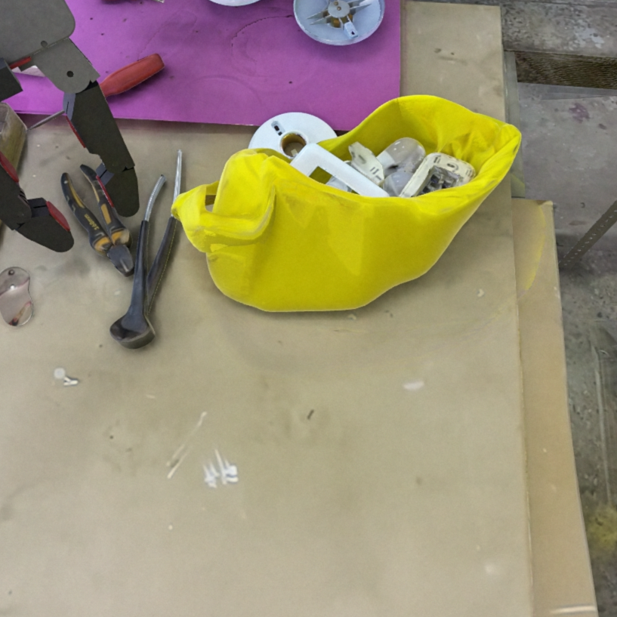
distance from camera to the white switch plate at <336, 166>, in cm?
The white switch plate at <336, 166> is at a depth of 63.1cm.
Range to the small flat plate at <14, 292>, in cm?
The camera is separated from the small flat plate at <14, 292> by 66.0cm.
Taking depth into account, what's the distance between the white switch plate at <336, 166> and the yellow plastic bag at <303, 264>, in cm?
The distance from the white switch plate at <336, 166> to the yellow plastic bag at <303, 264> is 12.8cm.
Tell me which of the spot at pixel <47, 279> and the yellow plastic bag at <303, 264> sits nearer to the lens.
Of the two, the spot at pixel <47, 279> and the yellow plastic bag at <303, 264>, the one nearest the camera is the yellow plastic bag at <303, 264>.
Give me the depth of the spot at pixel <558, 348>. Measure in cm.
The camera's distance to the spot at pixel <558, 348> comes out to 63.4cm.
